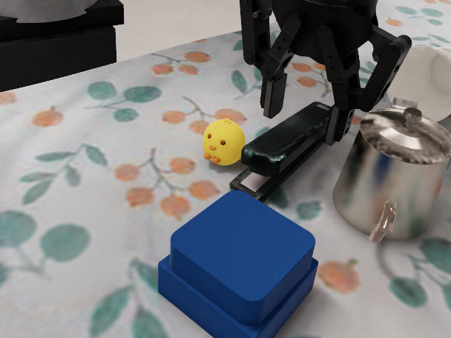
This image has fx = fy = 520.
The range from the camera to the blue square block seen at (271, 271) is 27.5 centimetres.
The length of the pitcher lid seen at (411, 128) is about 6.4 centimetres.
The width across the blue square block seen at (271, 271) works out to 8.1 centimetres.
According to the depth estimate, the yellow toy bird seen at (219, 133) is 40.4 centimetres from the camera.
